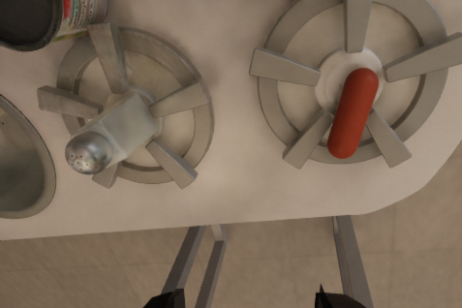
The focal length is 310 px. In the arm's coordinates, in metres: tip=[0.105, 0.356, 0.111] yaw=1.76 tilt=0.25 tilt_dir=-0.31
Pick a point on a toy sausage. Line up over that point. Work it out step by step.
Toy sausage: at (353, 90)
Going straight down, the gripper lands at: (272, 144)
Error right in the picture ≈ 0.052 m
Error up in the picture ≈ 0.056 m
Picture right, in the arm's axes = (cos(yaw), sin(yaw)) = (cos(1.76), sin(1.76)) = (-0.188, 0.982)
Picture up, in the arm's axes = (-sin(yaw), cos(yaw)) = (-0.982, -0.188)
Move = error right × picture right + error up × picture up = 0.052 × (-0.188, 0.982) + 0.056 × (-0.982, -0.188) = (-0.065, 0.041) m
Goal = tip + move = (0.105, 0.356) + (-0.065, 0.041) = (0.040, 0.397) m
Length of the move = √((-0.065)² + 0.041²) = 0.077 m
Lined up already (within 0.02 m)? 0.077 ≥ 0.02, so no
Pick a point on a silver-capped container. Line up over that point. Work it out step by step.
Silver-capped container: at (138, 126)
Going straight down, the gripper lands at: (272, 144)
Error right in the picture ≈ -0.097 m
Error up in the picture ≈ 0.027 m
Picture right, in the arm's axes = (cos(yaw), sin(yaw)) = (cos(1.76), sin(1.76)) = (-0.188, 0.982)
Picture up, in the arm's axes = (-sin(yaw), cos(yaw)) = (-0.982, -0.188)
Move = error right × picture right + error up × picture up = -0.097 × (-0.188, 0.982) + 0.027 × (-0.982, -0.188) = (-0.008, -0.100) m
Goal = tip + move = (0.105, 0.356) + (-0.008, -0.100) = (0.097, 0.256) m
Length of the move = √((-0.008)² + (-0.100)²) = 0.100 m
Lined up already (within 0.02 m)? 0.100 ≥ 0.02, so no
